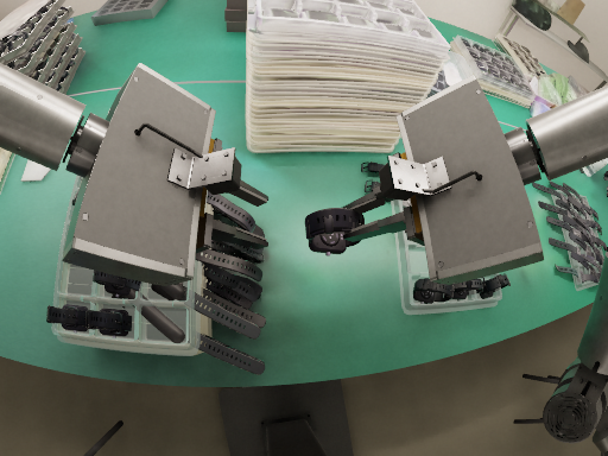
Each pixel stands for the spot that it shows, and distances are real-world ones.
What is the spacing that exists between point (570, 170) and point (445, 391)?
1.351 m

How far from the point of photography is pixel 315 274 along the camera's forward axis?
482 mm

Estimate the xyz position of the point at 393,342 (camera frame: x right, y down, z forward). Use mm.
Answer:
(152, 194, 457)

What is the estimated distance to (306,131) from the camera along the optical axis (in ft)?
1.670

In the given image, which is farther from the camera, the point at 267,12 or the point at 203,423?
the point at 203,423

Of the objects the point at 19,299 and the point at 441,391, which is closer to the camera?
the point at 19,299

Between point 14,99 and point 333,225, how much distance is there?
270 mm

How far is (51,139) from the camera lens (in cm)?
12.2

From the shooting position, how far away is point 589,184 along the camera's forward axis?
74.0cm

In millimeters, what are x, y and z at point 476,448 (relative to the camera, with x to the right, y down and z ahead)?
(875, 1116, 1013)

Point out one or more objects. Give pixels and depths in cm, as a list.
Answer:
- buckled watch (331, 239): 32.2 cm

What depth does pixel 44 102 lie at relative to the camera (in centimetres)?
11.3

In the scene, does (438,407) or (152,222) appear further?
(438,407)

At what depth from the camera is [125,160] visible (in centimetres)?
15.9

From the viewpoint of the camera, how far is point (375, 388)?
1.096 m

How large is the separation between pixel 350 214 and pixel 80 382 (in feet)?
4.552

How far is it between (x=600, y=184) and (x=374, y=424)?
4.586 feet

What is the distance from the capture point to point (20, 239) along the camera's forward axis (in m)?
0.411
